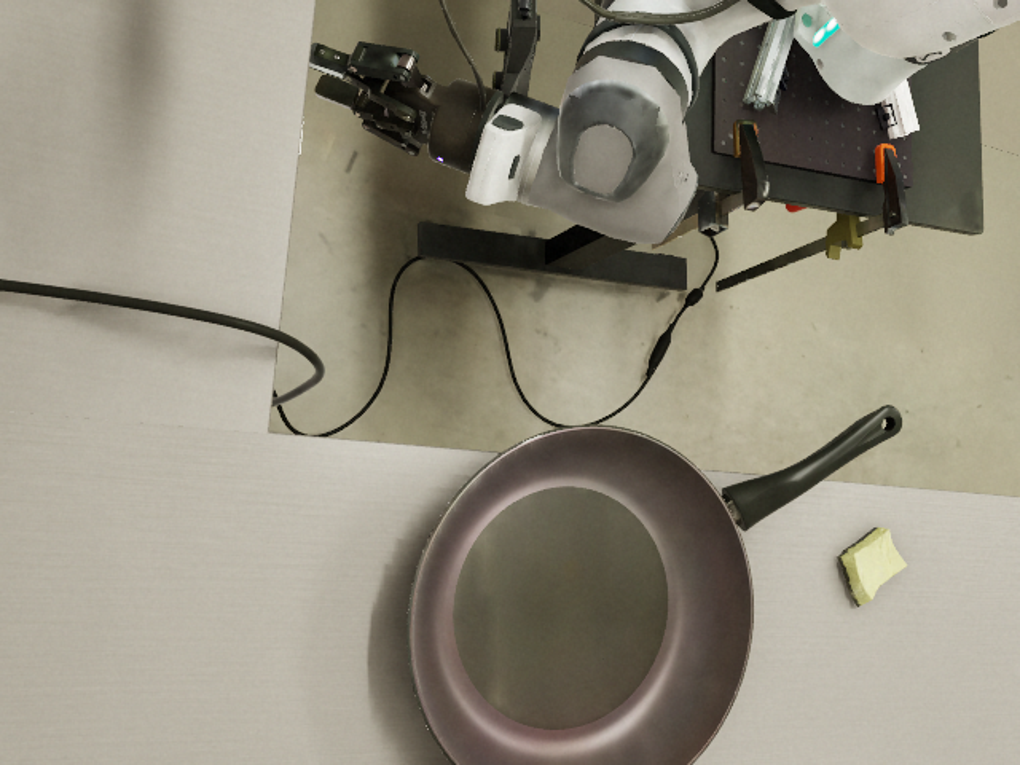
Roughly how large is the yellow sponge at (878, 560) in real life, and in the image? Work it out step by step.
Real size ≈ 6.3 cm
Endpoints: (844, 578), (897, 551)
Size in the image = √((897 - 844)² + (578 - 551)²) = 59 px
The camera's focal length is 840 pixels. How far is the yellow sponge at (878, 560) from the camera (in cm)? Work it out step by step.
Depth = focal length · real size / size in the image = 840 · 6.3 / 59 = 89.7 cm
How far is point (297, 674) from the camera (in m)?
0.640
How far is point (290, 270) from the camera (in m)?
1.577
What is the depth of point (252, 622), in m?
0.631
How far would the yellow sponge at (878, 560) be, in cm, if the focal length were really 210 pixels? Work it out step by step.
Depth = focal length · real size / size in the image = 210 · 6.3 / 59 = 22.4 cm
